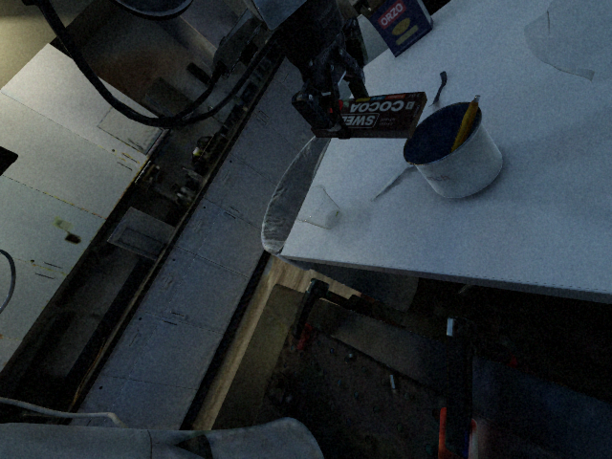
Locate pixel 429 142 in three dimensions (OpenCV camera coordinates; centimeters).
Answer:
(18.8, -13.1, 36.7)

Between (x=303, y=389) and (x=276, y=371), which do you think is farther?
(x=276, y=371)

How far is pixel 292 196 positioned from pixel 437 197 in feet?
2.351

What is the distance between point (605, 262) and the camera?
21.3 centimetres

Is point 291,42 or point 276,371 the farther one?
point 276,371

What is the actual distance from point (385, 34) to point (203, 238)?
1778mm

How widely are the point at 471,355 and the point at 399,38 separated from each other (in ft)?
2.669

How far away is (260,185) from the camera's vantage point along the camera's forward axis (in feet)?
7.422

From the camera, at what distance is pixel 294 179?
1.035m

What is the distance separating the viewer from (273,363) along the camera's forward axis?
39.8cm

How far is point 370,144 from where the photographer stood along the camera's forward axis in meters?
0.598

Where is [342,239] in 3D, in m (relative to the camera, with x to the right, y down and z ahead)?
(0.076, 0.021, 0.502)

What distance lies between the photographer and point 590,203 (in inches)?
9.41

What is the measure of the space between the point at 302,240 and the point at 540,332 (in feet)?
2.551

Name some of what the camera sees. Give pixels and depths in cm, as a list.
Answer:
- brown candy box (375,120): 33.6 cm
- clear plastic container (307,210): 56.8 cm

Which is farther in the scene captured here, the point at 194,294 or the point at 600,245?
the point at 194,294

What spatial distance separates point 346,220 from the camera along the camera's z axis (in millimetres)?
524

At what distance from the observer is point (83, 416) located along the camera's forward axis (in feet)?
1.141
